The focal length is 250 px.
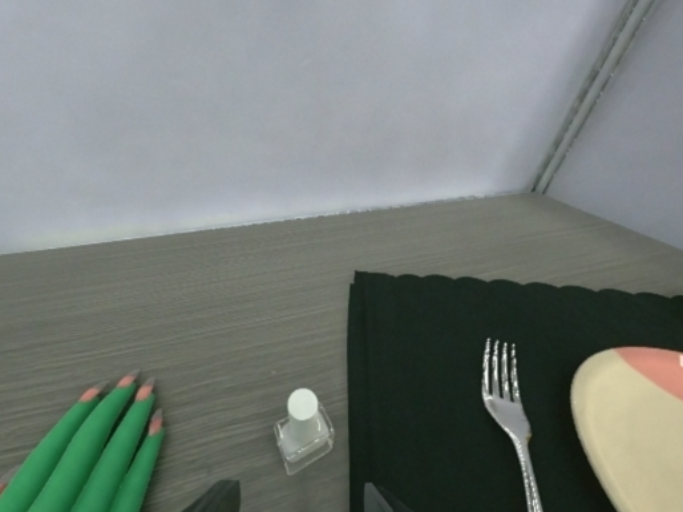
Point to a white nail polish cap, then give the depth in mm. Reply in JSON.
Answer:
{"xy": [304, 427], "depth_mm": 127}

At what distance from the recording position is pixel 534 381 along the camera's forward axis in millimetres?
221

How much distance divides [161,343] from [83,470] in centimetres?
10.1

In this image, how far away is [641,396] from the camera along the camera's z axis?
21.3cm

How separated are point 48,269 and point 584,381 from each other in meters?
0.559

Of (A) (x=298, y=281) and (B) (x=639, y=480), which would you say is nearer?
(B) (x=639, y=480)

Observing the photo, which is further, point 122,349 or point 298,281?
point 298,281

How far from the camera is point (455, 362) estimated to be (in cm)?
22.6

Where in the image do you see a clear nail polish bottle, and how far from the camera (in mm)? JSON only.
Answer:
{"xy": [298, 454], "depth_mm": 135}

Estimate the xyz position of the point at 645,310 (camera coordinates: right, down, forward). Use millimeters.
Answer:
(302, 57, 302)

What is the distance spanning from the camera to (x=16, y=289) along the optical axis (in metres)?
0.242

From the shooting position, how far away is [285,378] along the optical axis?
20.0 centimetres

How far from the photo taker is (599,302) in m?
0.307

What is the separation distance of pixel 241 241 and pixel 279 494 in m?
0.293

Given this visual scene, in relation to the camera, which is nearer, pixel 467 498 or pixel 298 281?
pixel 467 498

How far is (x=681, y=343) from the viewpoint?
269mm

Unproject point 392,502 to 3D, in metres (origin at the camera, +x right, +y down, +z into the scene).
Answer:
(0.014, 0.078, 0.081)

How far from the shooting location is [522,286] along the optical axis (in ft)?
1.044

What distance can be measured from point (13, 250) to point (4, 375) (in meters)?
0.279
